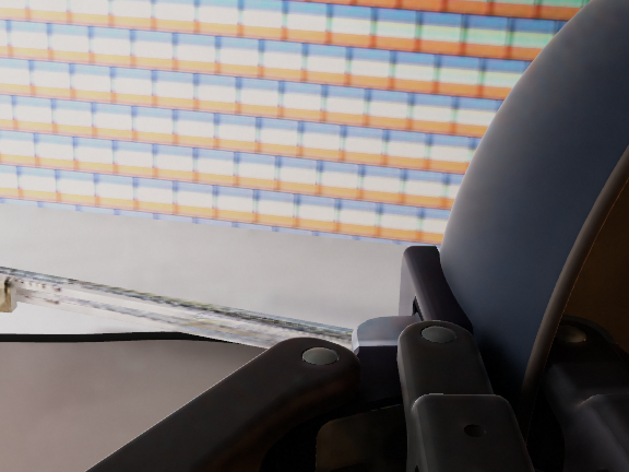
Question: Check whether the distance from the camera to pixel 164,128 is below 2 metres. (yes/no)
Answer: Yes

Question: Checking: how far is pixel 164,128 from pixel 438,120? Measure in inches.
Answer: 11.4 inches

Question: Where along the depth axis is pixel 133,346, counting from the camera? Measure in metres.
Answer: 1.069 metres

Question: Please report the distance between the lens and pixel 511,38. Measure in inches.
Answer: 31.9 inches

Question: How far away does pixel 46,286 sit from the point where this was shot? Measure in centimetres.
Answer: 100.0 centimetres

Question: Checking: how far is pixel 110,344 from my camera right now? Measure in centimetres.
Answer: 107.1 centimetres

